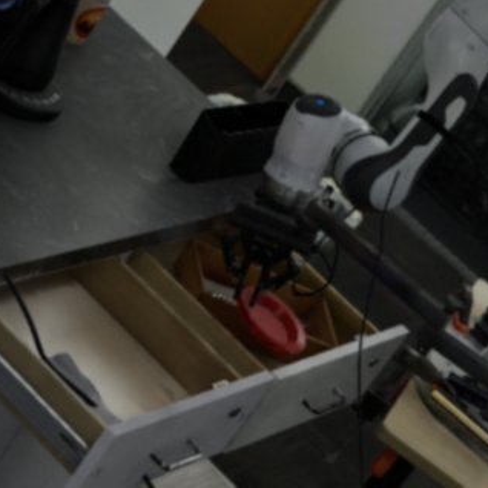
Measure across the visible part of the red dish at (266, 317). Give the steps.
True span ≈ 13.0 cm
Edges: (240, 291), (300, 351)
Apparent span = √((300 − 240)² + (351 − 291)²) = 85 px
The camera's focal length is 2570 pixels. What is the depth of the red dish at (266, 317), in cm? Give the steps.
Depth = focal length × true span ÷ apparent span = 2570 × 13.0 ÷ 85 = 393.1 cm
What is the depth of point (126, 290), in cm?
394.0
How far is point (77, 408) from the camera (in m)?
3.556
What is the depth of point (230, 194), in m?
4.163
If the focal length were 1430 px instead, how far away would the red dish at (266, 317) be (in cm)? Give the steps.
Depth = focal length × true span ÷ apparent span = 1430 × 13.0 ÷ 85 = 218.7 cm
